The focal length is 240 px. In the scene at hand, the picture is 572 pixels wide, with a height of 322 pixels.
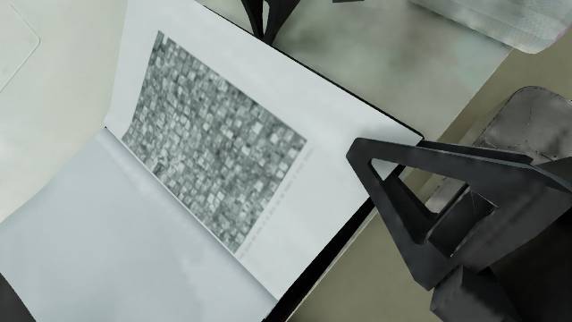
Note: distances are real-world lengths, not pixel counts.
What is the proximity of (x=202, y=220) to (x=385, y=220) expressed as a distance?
7.03 inches

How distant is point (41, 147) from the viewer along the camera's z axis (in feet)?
1.127

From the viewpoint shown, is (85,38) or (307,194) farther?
(85,38)

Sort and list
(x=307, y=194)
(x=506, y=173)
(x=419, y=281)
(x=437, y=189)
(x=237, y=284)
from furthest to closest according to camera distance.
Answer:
(x=437, y=189) → (x=237, y=284) → (x=307, y=194) → (x=419, y=281) → (x=506, y=173)

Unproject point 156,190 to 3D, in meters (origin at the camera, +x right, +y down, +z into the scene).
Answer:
(-0.144, 0.032, 0.267)

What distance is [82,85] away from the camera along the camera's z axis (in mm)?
347

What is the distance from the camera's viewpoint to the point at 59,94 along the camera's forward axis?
35.6 cm

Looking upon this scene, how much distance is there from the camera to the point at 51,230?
0.897ft

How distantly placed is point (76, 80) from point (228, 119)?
0.309 m

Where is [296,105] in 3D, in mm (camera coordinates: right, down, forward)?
(7, -40, 170)

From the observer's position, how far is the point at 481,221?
0.099 meters

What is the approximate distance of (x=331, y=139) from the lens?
161mm

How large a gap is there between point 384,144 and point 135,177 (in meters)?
0.273

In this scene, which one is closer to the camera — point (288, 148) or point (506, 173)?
point (506, 173)

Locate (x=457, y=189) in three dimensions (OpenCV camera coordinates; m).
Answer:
(0.442, 0.073, 0.619)

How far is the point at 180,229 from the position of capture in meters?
0.252

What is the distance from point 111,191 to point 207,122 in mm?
162

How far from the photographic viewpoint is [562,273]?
85 mm

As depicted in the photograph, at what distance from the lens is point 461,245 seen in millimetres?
100

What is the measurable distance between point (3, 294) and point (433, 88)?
1.829ft

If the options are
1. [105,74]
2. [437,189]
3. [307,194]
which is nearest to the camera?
[307,194]

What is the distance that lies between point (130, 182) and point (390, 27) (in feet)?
1.091

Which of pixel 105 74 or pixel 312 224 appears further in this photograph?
pixel 105 74
